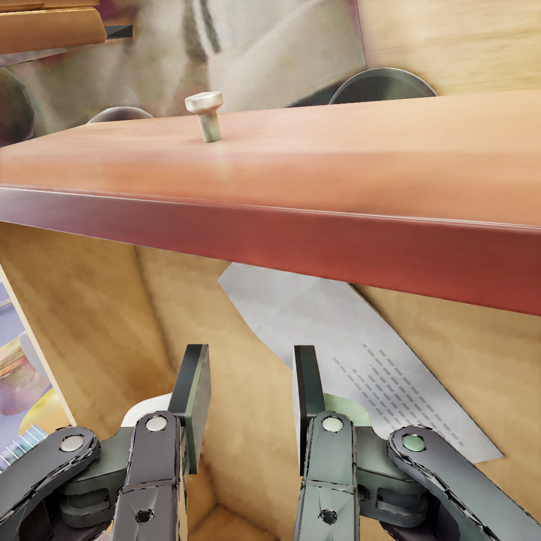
Is pixel (354, 84) farther from the camera than pixel (322, 283)?
Answer: Yep.
Can you tell how far pixel (218, 388) is from the camera? Roughly is fine. Reply in plain English.
Answer: The camera sees pixel (218, 388) at a depth of 14 in.
What is the Euclidean distance between pixel (285, 35) and pixel (173, 168)? Roughly is fine. Reply in plain English.
Answer: The distance separating pixel (285, 35) and pixel (173, 168) is roughly 50 in.
From where this photo was taken, how far away is pixel (285, 35)? Roughly is fine. Reply in plain English.
Answer: The photo places pixel (285, 35) at a depth of 50 in.
Please compare pixel (403, 118) and pixel (486, 169) and say which is nearer to the camera. Reply in plain English.
Answer: Between pixel (486, 169) and pixel (403, 118), the nearer to the camera turns out to be pixel (486, 169).
Please determine how far apart pixel (322, 283) and pixel (354, 84) are. Roughly is fine. Reply in plain English.
Answer: The distance separating pixel (322, 283) and pixel (354, 84) is roughly 42 in.
From this vantage point, how far off is pixel (173, 168)? Roughly is fine. Reply in plain English.
Answer: Measured from the camera, pixel (173, 168) is 6 in away.
